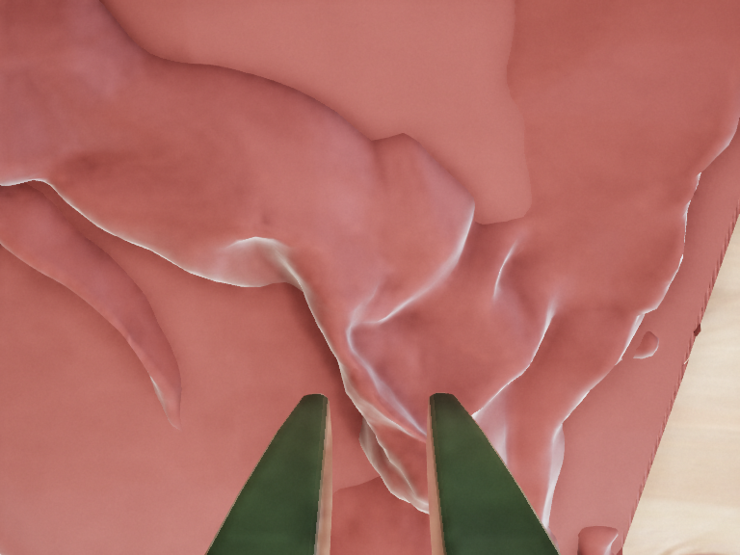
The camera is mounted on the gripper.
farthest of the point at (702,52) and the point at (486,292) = The point at (486,292).
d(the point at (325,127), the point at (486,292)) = 0.05 m.
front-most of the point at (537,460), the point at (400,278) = The point at (400,278).
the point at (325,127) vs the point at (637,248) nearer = The point at (325,127).
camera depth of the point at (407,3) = 0.15 m.
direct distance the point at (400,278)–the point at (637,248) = 0.06 m.
